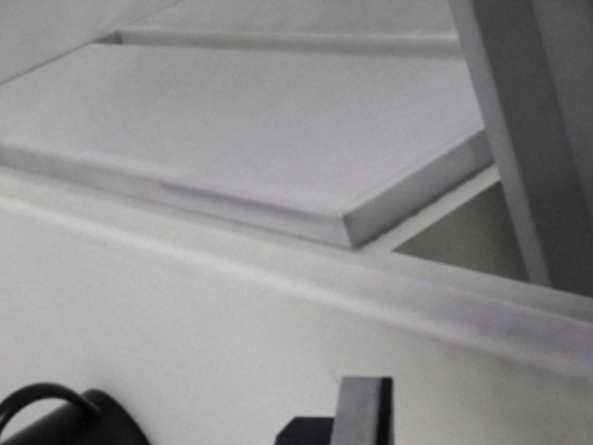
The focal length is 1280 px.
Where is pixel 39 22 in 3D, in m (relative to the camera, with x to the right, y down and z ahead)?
(-0.264, -0.206, 1.345)

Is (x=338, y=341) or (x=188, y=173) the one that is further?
(x=188, y=173)

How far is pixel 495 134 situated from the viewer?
58.4 centimetres

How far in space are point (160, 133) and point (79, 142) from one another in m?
0.07

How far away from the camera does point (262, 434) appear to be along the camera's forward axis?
0.62m

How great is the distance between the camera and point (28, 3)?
1.48 m

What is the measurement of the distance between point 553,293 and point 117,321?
28.6 centimetres

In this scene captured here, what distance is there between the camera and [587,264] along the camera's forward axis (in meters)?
0.62

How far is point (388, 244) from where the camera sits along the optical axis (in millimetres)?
596

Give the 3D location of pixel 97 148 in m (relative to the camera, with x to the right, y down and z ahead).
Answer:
(-0.127, -0.047, 0.833)

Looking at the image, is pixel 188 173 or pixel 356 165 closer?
pixel 356 165

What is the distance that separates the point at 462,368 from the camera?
1.454 feet

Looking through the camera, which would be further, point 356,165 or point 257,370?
point 356,165

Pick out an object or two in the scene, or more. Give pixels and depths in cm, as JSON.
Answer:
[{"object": "white rectangular panel", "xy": [314, 163], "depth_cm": 66.9}]

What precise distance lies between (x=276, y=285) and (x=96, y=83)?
1.673 feet

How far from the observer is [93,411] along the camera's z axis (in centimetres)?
75.5

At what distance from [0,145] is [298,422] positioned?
0.80 meters

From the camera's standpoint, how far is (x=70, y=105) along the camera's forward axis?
3.169 feet
